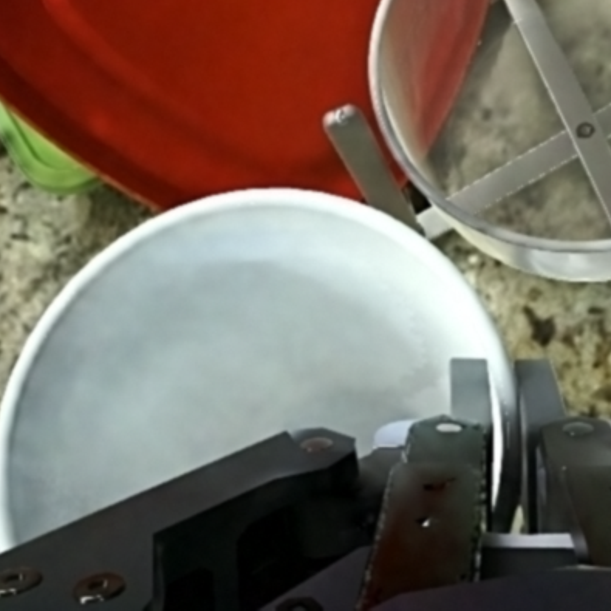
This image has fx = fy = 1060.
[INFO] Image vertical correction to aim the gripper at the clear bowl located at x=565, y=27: up
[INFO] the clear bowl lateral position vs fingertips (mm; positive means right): 27
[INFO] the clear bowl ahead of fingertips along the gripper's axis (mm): 171
